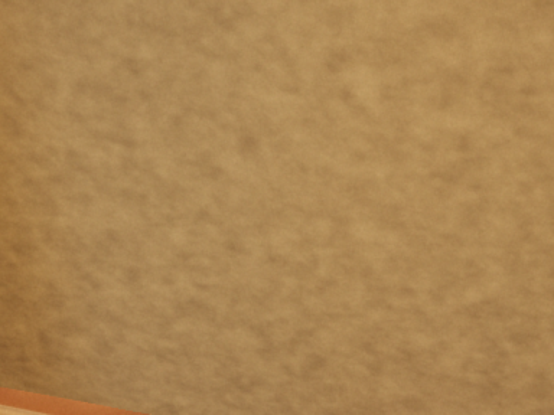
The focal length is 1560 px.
1. between the spot at x=5, y=299 and the spot at x=178, y=92 which is further from camera
Return JSON.
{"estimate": "spot at x=5, y=299"}
2. How far away from the viewer does the spot at x=136, y=356 sit? [cm] Return JSON.
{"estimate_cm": 42.1}
3. Taking 80 centimetres as the threshold, is the spot at x=537, y=311 beyond it from the camera? Return JSON.
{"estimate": false}
4. Estimate depth: the spot at x=218, y=352. [cm] Return JSON.
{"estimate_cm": 41.1}
5. camera to the spot at x=284, y=54 distance pls
[cm] Return JSON.
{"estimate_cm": 32.8}
6. Give me the depth of the spot at x=507, y=301. [cm] Return JSON.
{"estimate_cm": 36.8}
